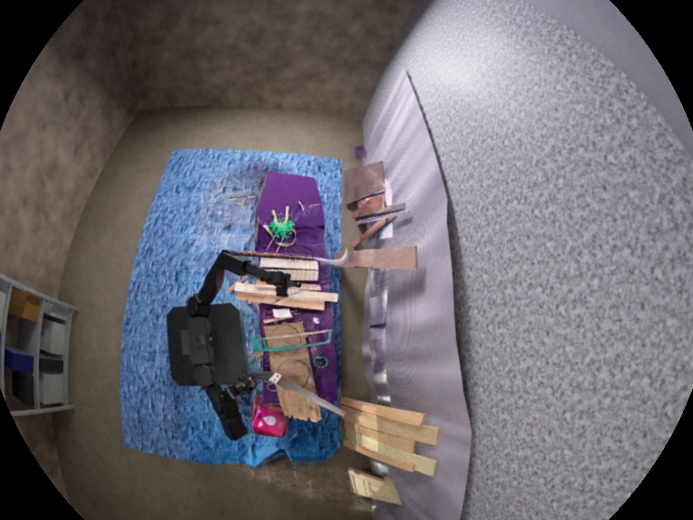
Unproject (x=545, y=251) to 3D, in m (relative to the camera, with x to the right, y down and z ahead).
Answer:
(0.686, -0.028, 0.689)

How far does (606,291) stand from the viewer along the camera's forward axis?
1.465 ft

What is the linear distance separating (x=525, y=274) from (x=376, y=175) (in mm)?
1734

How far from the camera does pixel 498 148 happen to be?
90.9cm

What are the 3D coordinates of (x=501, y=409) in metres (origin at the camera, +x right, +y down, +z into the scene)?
(0.615, 0.592, 0.758)

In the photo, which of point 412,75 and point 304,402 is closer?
point 304,402

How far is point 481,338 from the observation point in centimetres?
96.3

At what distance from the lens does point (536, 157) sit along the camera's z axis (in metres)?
0.715

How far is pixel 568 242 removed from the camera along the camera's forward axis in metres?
0.596

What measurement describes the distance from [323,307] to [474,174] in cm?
119.1

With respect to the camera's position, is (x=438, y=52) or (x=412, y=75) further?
(x=412, y=75)

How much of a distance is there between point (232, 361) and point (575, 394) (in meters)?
1.933

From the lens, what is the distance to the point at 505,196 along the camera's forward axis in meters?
0.890

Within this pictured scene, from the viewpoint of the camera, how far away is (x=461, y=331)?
110.2 centimetres

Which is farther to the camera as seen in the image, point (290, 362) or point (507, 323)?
point (290, 362)

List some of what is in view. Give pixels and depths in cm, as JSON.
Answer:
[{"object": "hand saw", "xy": [270, 378], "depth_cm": 120.4}, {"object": "leaning wooden planks", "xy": [366, 182], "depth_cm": 236.8}, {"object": "long brown rod", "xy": [245, 253], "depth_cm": 158.7}, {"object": "teal hacksaw", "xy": [327, 341], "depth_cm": 149.0}]

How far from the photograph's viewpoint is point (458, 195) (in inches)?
47.80

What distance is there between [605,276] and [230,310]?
6.837 feet
